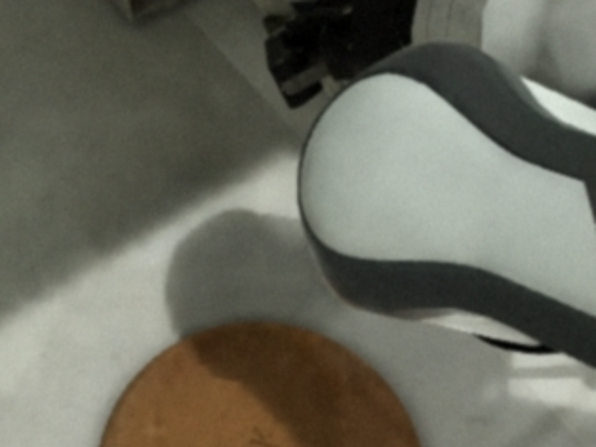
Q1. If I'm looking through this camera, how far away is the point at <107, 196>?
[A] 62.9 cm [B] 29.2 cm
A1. [A] 62.9 cm

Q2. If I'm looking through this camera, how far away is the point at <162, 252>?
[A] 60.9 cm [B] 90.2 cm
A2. [A] 60.9 cm

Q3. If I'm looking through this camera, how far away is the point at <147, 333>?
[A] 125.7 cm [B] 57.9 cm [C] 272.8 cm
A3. [B] 57.9 cm

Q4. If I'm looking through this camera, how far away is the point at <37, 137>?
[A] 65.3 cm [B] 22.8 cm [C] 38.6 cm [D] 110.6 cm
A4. [A] 65.3 cm

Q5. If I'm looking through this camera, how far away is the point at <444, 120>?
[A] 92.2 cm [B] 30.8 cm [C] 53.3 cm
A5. [B] 30.8 cm

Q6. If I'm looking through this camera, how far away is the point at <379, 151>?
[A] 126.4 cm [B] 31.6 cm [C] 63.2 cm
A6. [B] 31.6 cm

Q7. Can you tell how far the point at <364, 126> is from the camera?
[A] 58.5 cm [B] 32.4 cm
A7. [B] 32.4 cm

